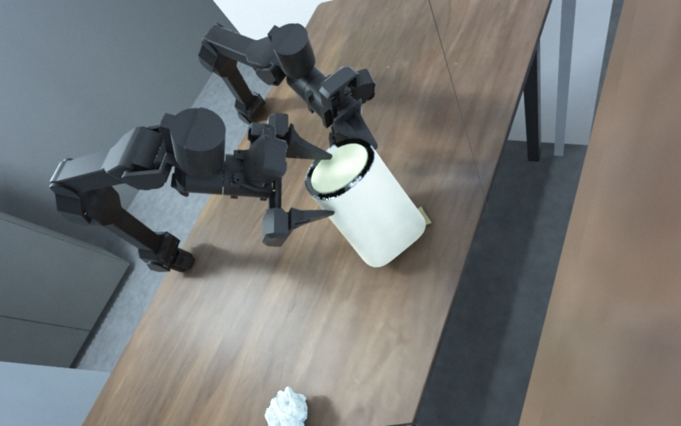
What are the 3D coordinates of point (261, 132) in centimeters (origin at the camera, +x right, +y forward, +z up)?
(-9.9, 43.3, 10.0)

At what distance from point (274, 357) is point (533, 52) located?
80.9 centimetres

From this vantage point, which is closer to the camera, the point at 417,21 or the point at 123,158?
the point at 123,158

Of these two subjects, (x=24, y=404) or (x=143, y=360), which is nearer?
(x=143, y=360)

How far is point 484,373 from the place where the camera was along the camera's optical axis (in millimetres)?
1142

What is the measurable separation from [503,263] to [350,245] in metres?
0.802

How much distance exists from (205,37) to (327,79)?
0.356m

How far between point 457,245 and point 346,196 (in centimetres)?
24.3

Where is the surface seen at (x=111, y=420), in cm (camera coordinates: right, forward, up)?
(-52.8, 80.3, -47.7)

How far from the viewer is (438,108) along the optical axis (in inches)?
29.96

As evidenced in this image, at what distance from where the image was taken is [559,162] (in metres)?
1.328

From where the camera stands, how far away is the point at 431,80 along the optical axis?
2.644 ft

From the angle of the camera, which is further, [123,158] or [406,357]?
[406,357]

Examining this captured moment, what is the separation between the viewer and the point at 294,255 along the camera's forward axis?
76.6cm

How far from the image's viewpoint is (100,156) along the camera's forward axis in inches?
18.89

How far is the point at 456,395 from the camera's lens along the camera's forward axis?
1.151 meters

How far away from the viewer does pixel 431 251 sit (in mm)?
625
